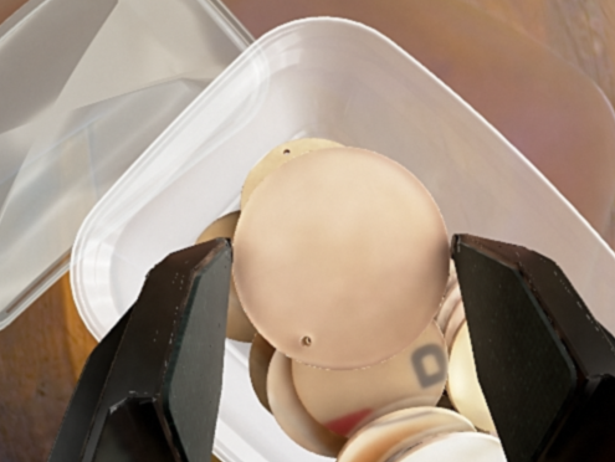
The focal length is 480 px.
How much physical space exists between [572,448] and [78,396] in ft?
0.230

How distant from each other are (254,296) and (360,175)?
35mm

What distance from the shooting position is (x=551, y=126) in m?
0.182

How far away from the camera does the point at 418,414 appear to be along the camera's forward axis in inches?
5.19

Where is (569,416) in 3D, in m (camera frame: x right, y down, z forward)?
(0.035, 0.025, 0.054)

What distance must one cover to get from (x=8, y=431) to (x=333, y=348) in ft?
0.538

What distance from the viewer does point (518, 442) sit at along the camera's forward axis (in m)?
0.066

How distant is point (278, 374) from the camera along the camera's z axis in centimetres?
14.6

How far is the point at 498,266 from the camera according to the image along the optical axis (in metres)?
0.077

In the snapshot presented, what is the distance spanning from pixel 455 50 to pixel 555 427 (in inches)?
6.60

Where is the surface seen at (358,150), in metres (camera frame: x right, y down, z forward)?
(0.011, -0.018, 0.105)

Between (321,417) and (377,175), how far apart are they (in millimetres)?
81

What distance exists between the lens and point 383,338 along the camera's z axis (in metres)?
0.100

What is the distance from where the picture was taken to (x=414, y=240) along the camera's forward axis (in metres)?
0.102

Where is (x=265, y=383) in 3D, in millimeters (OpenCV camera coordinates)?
(-14, 51, 155)

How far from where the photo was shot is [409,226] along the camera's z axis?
103 mm

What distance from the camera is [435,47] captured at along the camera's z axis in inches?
7.29
